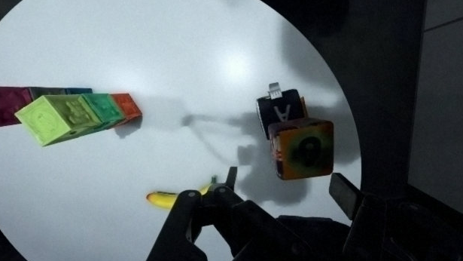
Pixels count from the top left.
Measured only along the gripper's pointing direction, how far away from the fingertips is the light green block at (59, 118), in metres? 0.064m in the pointing direction.
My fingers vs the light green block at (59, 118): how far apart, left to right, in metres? Looks like 0.287m left.
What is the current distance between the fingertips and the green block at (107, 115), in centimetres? About 31.5cm from the green block at (107, 115).
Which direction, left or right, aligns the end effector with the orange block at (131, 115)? From what I can see, left.
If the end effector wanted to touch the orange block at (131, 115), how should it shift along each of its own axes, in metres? It's 0.278m left, 0.030m up and 0.190m forward in the gripper's frame.
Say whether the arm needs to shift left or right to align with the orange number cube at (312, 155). For the orange number cube at (312, 155), it's right.
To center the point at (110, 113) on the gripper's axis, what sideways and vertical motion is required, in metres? In the gripper's frame, pointing the fingers straight at the point at (110, 113) calls for a shift of 0.284m left and 0.039m up.
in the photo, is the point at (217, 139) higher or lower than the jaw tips The point at (217, 139) is higher in the photo.
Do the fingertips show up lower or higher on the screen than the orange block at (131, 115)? The fingertips are lower in the camera image.
